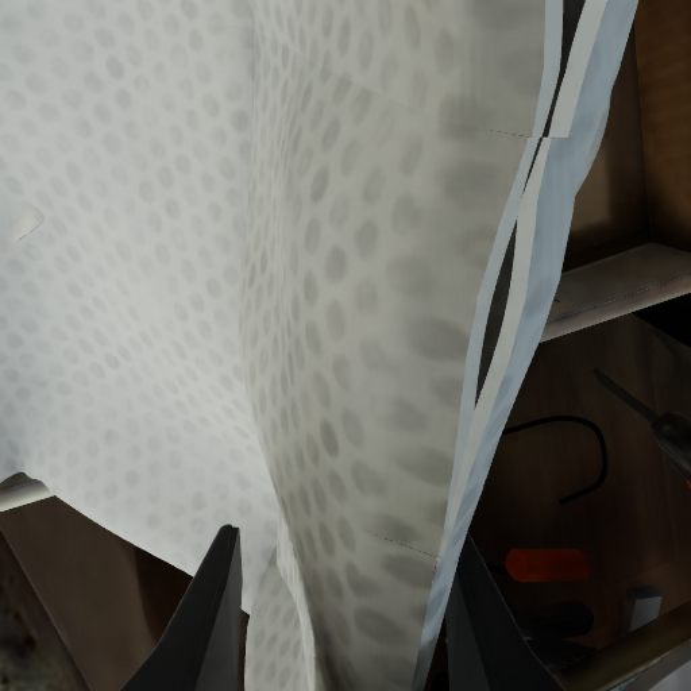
1. What's the camera's distance to pixel [107, 541] in millimeters?
557 mm.
2. Pixel [416, 684]: less than 40 mm from camera? True or false?
False.
3. Is it the case that pixel [250, 405] lies farther from the camera than pixel [324, 613]? True or false?
True.
4. Camera-to-pixel [304, 150] range in millimeters?
97 mm.
5. Give the 3D distance separating pixel [107, 541] and pixel [324, 613]. In millimeters, please.
490 mm.
6. Between pixel [107, 605] and pixel [85, 513], which is further from where the shot was taken?
Pixel [107, 605].
7. Please determine how far apart pixel [304, 150] and pixel [107, 605] are. In millimeters, please.
470 mm.
